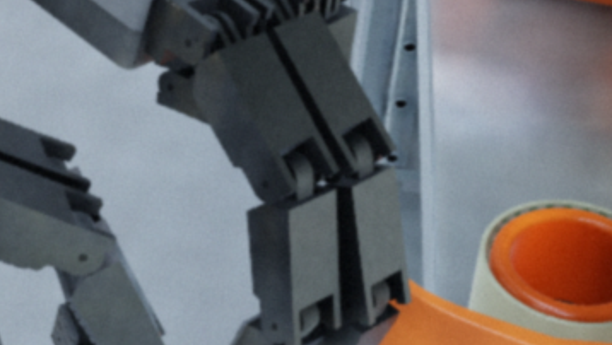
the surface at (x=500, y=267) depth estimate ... 103 centimeters
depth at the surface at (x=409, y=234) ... 171 centimeters
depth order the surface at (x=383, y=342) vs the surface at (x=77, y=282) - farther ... The surface at (x=383, y=342)
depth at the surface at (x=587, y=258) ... 107 centimeters
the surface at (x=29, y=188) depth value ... 74 centimeters
